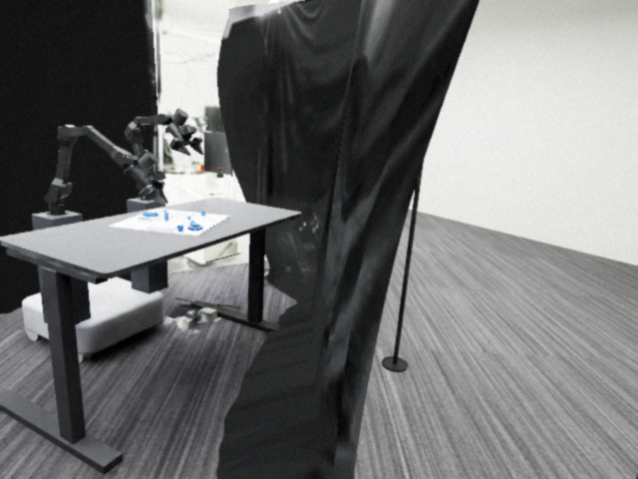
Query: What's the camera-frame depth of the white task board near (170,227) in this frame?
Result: About 1.73 meters.
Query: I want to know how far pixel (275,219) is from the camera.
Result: About 2.08 meters.
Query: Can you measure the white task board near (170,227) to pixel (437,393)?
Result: About 1.45 meters.
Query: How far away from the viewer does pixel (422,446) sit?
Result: About 1.69 meters.
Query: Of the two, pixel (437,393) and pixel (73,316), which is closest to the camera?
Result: Pixel (73,316).
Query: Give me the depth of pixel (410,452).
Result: About 1.65 meters.
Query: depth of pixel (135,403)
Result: About 1.82 meters.
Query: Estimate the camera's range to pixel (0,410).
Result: About 1.72 meters.
